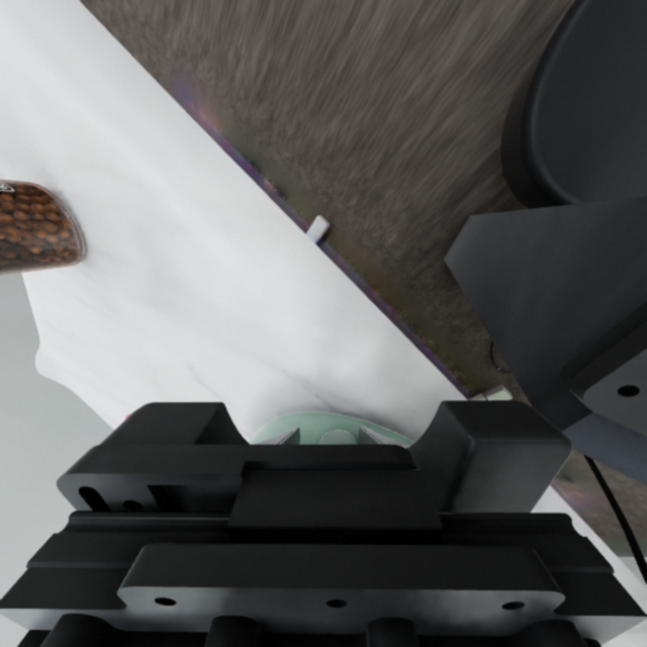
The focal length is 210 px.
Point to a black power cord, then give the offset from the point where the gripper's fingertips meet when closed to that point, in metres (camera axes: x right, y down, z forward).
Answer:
(619, 514), offset (0.318, 0.132, 0.083)

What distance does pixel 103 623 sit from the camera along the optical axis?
28mm

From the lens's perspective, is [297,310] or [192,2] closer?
[297,310]

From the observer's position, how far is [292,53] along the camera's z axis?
0.664 meters

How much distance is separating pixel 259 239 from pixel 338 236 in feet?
2.423

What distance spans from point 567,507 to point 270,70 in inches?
46.10

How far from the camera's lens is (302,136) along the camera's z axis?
74.4 centimetres

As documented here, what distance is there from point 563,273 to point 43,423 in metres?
1.644

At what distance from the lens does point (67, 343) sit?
1.245 feet

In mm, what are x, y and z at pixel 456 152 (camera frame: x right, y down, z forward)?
(382, -493, 614)

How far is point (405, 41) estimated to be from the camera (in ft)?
1.857

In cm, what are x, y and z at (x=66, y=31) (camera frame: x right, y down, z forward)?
(-18.5, -20.9, 15.3)

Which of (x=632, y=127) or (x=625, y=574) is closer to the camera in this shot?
(x=625, y=574)

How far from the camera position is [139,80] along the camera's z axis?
153 mm

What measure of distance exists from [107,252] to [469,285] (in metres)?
0.508

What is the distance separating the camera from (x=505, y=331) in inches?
8.62

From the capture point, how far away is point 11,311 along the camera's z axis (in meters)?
1.066

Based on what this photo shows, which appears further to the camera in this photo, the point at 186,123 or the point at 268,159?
the point at 268,159
